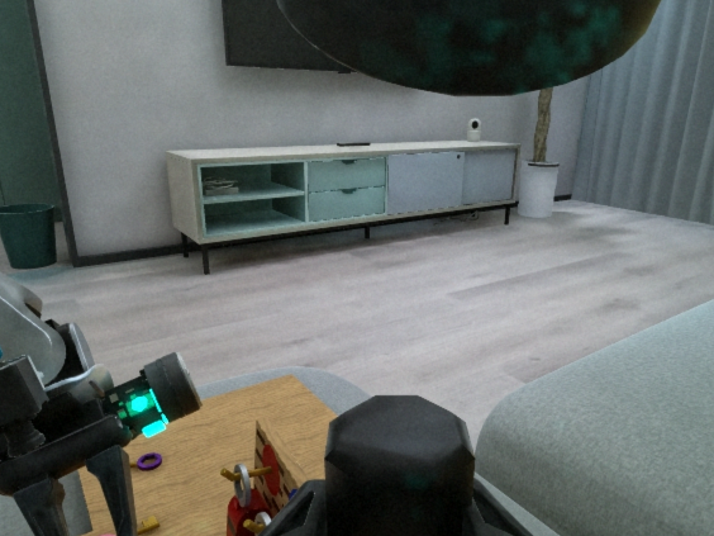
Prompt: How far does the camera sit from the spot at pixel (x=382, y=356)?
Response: It's 1.58 metres away.

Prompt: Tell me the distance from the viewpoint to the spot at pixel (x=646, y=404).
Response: 0.66 metres, roughly.

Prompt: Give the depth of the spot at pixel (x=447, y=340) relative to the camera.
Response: Roughly 1.69 metres.

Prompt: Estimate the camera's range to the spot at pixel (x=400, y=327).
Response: Depth: 1.78 metres.

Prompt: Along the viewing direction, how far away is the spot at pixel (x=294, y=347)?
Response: It's 1.63 metres away.

